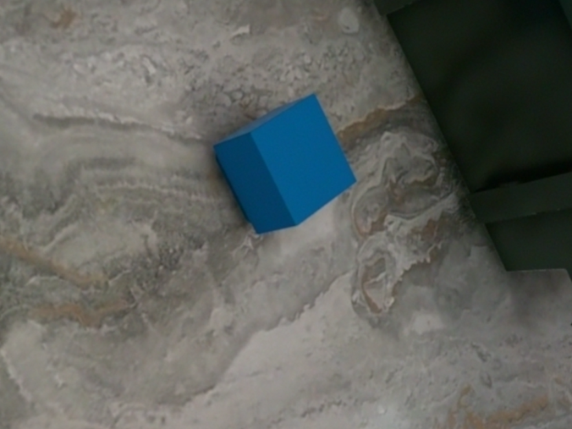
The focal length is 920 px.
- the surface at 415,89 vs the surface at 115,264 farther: the surface at 415,89
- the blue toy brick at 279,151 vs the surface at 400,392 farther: the surface at 400,392
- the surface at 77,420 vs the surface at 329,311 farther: the surface at 329,311
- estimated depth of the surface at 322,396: 30.4 cm
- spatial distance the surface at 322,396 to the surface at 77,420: 8.9 cm
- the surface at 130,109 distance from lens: 27.3 cm
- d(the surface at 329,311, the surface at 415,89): 10.2 cm
